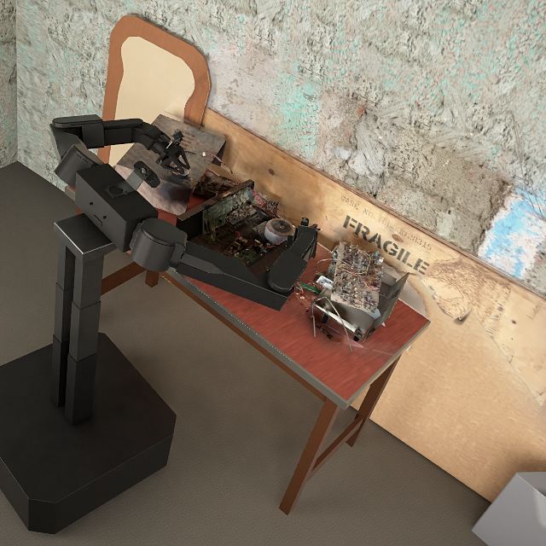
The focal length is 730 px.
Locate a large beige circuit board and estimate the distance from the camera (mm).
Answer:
(362,266), 2632 mm

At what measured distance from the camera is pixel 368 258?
2.670 m

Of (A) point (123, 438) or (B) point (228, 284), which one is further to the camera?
(A) point (123, 438)

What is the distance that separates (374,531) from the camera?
9.357 ft

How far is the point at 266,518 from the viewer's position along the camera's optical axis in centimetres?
279.3

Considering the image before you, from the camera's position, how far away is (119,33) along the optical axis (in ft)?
10.220

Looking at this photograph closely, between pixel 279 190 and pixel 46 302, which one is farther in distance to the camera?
pixel 46 302

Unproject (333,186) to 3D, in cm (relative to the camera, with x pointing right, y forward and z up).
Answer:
(23.8, 286.1, 33.8)

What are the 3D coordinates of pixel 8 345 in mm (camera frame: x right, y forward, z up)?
(-1127, 3118, -310)

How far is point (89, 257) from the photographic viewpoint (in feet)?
6.891

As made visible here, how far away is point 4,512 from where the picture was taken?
2.585m

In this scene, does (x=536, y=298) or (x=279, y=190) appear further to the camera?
(x=279, y=190)

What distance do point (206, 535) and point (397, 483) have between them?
84.1 centimetres

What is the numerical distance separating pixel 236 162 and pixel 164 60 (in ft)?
1.694

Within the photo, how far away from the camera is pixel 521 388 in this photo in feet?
9.086

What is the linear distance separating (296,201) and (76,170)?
1049 millimetres

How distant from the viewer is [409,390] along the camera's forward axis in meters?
3.065

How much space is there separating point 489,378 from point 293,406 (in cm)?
85.9
